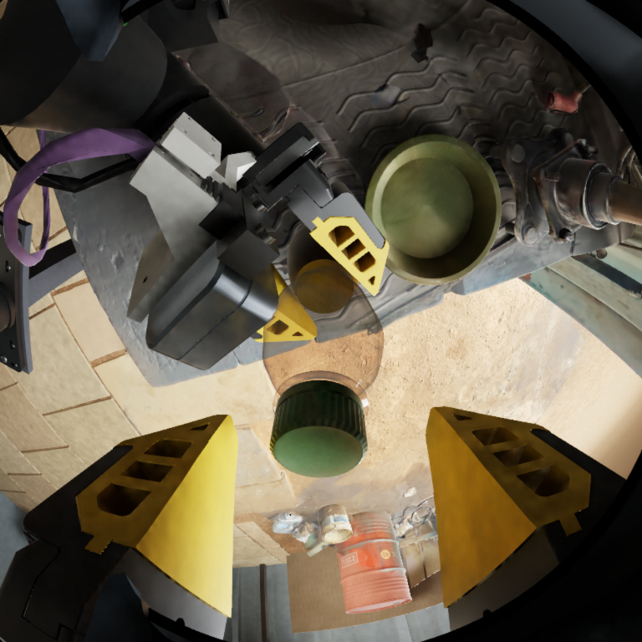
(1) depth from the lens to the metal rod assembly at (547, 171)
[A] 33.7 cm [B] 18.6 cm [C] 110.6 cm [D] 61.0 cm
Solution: B
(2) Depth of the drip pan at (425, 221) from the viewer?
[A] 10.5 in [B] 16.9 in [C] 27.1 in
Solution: A
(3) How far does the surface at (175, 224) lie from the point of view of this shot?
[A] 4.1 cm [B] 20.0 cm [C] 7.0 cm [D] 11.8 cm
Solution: C
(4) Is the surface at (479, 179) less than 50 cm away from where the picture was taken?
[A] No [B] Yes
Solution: B
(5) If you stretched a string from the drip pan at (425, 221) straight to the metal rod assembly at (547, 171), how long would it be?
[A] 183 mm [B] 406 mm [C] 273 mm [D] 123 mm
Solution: D
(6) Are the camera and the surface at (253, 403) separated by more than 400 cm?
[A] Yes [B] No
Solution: B
